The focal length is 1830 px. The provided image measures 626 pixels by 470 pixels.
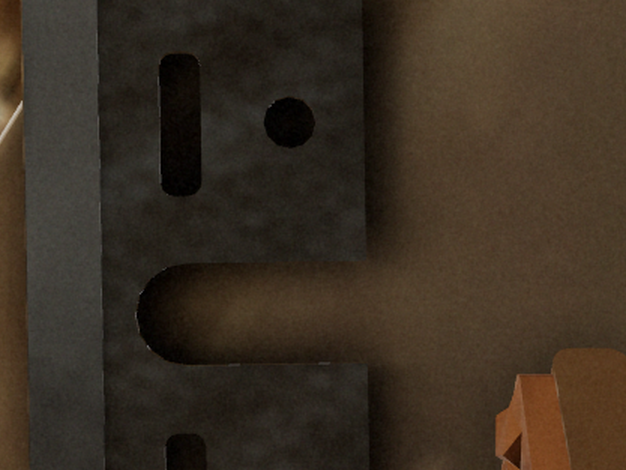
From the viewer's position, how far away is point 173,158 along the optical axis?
135 mm

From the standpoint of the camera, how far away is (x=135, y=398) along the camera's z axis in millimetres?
131

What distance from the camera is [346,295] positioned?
0.135 meters

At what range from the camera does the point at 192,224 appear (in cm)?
13.2

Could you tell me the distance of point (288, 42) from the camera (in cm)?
13.2

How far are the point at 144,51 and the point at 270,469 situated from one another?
1.24 inches

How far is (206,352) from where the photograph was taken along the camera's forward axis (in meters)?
0.135

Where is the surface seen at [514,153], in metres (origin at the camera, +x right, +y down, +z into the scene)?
(0.015, -0.006, 0.136)

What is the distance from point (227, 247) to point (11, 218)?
0.054 feet

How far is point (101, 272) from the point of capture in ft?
0.430

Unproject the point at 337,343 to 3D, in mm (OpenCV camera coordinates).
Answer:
(2, 8, 135)

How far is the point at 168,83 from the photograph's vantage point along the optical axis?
13.5 cm

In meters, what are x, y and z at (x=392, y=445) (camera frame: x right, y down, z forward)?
(0.006, 0.016, 0.135)

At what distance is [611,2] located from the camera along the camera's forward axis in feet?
0.447
